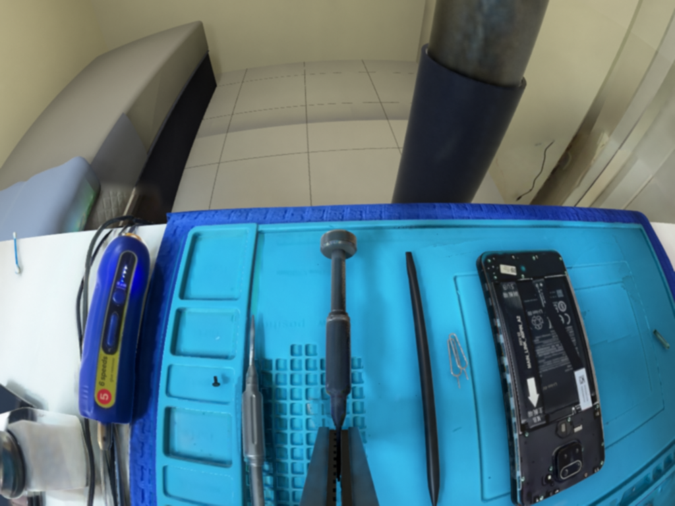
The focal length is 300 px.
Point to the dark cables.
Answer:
(121,491)

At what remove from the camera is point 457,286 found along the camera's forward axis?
0.566 ft

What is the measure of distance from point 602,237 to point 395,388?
0.756 ft

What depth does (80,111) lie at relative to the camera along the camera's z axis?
82.5 centimetres

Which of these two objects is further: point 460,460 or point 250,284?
point 250,284

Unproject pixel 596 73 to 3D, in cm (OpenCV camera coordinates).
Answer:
(79.8, -55.2, 54.3)

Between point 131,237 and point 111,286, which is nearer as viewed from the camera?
point 111,286

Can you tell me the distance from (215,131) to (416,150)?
1.403m

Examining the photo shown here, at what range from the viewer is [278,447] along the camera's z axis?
0.413 feet

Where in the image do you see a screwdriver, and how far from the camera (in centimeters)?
(341,248), 15.4 centimeters

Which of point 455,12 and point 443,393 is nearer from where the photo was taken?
point 443,393

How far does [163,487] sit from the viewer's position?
10.3 centimetres

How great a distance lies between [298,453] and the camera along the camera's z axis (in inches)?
4.95

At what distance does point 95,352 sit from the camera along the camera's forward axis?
4.63 inches

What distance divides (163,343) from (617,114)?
1.131 metres

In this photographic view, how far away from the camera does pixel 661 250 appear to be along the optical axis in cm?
18.6

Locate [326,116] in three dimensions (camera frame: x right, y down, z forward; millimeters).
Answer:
(-61, -759, 1541)

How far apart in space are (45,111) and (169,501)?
192.9 cm

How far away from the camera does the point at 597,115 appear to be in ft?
2.021
